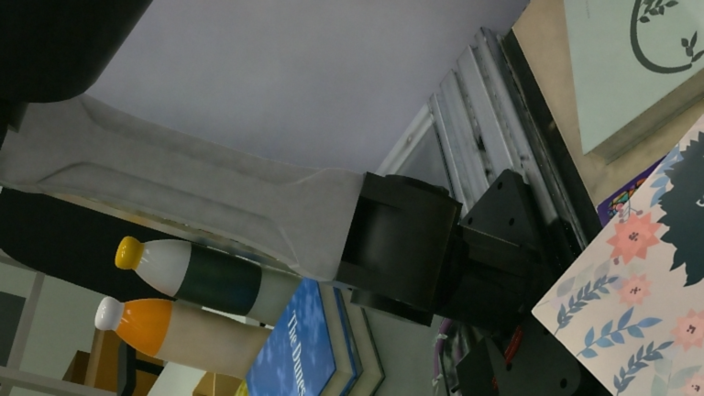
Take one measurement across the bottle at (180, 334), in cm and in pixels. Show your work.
Actual size ≈ 6.1 cm
Edges: (173, 362), (188, 305)
Size in the image = √((188 − 173)² + (362 − 305)²) = 59 px
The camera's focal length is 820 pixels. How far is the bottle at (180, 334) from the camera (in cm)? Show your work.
Distance = focal length × actual size / size in the image = 820 × 6.1 / 59 = 84.8 cm
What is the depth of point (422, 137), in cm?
78.9
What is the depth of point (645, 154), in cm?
51.0
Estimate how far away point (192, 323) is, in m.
0.850
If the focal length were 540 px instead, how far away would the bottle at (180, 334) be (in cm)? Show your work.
Distance = focal length × actual size / size in the image = 540 × 6.1 / 59 = 55.8 cm
